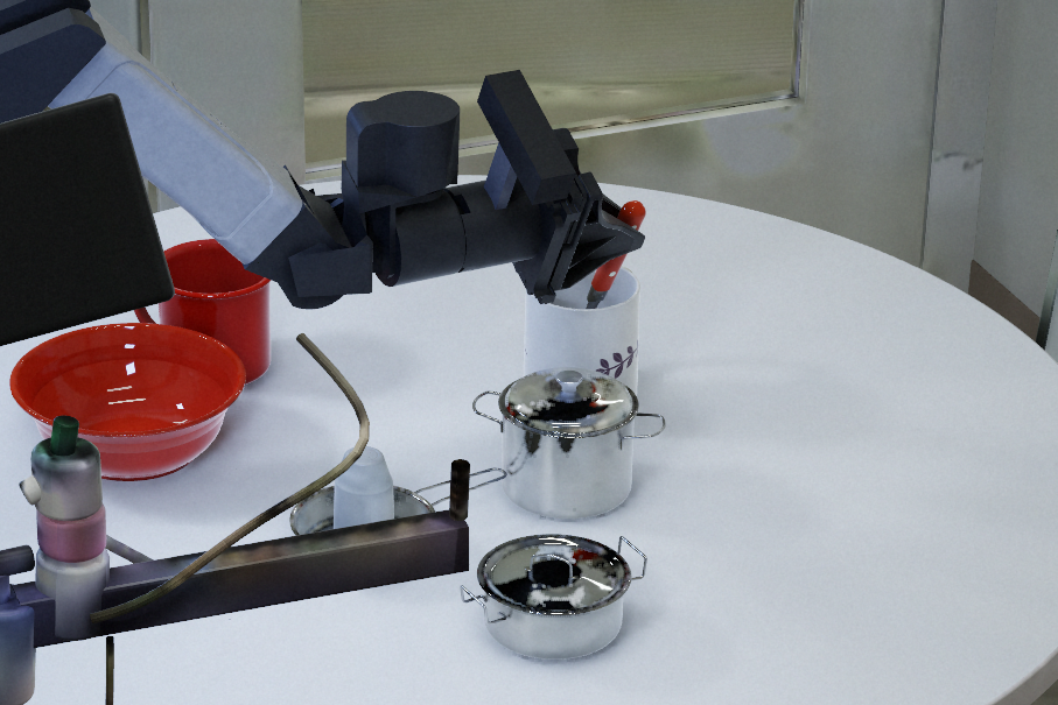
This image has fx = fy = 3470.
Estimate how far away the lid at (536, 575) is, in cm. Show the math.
Actual size ≈ 10.0 cm
Edges: (477, 575), (632, 575)
Apparent size = 632 - 477 = 155 px
Distance = focal length × actual size / apparent size = 3470 × 10.0 / 155 = 223.9 cm
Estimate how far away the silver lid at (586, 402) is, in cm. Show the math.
Actual size ≈ 9.6 cm
Edges: (498, 402), (639, 402)
Apparent size = 639 - 498 = 141 px
Distance = focal length × actual size / apparent size = 3470 × 9.6 / 141 = 236.3 cm
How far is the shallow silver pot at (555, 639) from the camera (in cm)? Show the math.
Actual size ≈ 9.1 cm
Edges: (484, 621), (619, 629)
Apparent size = √((619 - 484)² + (629 - 621)²) = 135 px
Distance = focal length × actual size / apparent size = 3470 × 9.1 / 135 = 233.9 cm
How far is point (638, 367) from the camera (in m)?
2.553
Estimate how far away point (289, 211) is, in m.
2.212
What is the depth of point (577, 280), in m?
2.354
